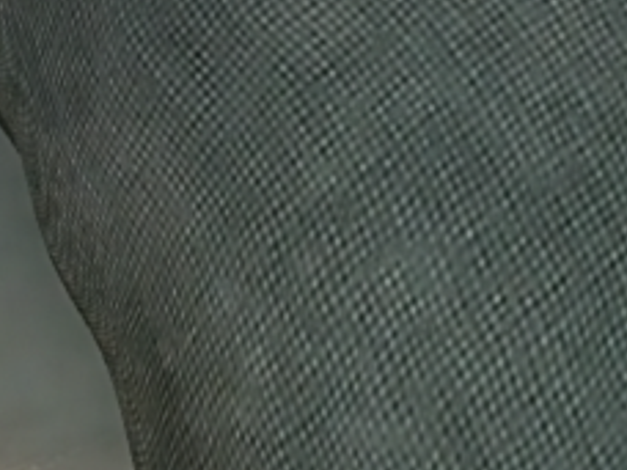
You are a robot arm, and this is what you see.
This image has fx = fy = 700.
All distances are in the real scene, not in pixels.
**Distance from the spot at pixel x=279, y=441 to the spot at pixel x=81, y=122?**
I'd say 4.9 cm.

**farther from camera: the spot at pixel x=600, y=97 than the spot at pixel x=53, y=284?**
No

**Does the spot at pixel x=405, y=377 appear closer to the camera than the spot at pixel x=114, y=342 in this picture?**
Yes

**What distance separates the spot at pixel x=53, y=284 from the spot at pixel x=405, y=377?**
I'd say 18.8 cm.

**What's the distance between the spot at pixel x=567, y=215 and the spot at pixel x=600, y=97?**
The distance is about 1.6 cm.

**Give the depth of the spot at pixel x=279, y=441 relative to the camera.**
Close to 7.5 cm.

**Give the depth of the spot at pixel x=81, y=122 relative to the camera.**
It's 9.0 cm away.

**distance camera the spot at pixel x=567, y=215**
Somewhere near 8.0 cm.

